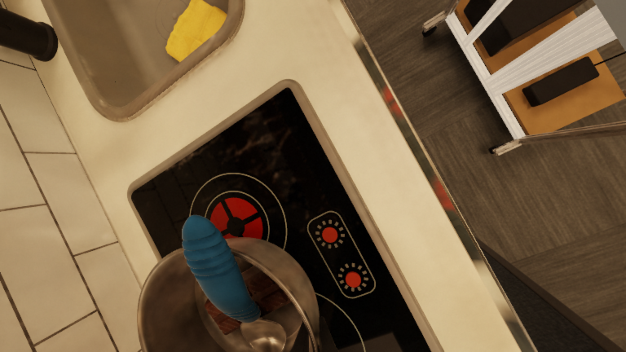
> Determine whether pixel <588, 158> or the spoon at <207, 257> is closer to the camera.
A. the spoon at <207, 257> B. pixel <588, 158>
A. the spoon at <207, 257>
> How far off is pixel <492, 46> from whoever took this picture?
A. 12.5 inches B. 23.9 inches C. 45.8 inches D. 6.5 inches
B. 23.9 inches
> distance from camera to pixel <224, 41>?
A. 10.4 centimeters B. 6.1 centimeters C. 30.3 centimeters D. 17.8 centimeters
D. 17.8 centimeters
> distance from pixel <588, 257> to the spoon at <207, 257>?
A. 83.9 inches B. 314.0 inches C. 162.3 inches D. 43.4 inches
D. 43.4 inches
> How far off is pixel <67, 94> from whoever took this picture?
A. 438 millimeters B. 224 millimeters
B. 224 millimeters
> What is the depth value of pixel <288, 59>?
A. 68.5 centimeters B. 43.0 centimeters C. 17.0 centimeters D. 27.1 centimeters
C. 17.0 centimeters
